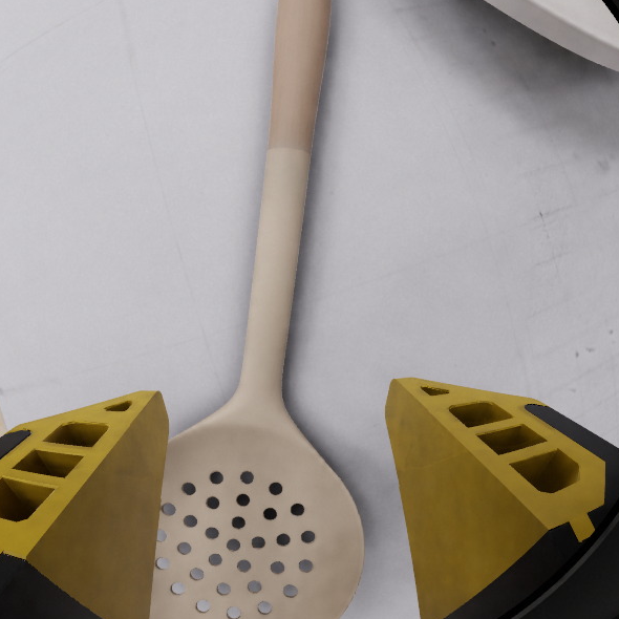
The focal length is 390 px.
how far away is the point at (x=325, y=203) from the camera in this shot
Roughly 15.6 cm.
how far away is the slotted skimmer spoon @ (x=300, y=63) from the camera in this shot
Roughly 13.5 cm.
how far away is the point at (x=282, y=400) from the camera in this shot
Roughly 15.4 cm.
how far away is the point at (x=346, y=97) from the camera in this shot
Roughly 15.3 cm.
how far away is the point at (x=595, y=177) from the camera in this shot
Roughly 15.5 cm.
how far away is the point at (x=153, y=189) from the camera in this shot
Roughly 15.5 cm.
